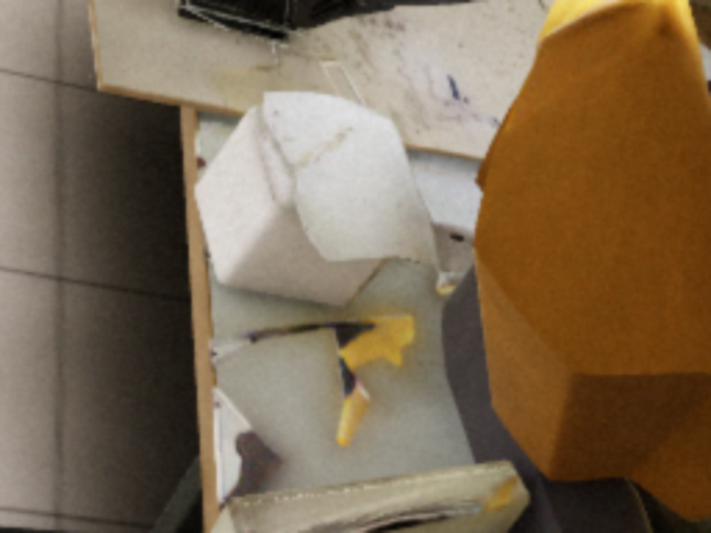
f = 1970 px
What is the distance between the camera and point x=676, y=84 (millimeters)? 1121
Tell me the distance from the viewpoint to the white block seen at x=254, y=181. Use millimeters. 1178
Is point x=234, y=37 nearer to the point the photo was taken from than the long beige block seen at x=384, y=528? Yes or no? no
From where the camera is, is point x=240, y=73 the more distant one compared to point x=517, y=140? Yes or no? yes
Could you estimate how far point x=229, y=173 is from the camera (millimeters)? 1207
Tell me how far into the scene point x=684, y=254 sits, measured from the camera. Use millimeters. 1080
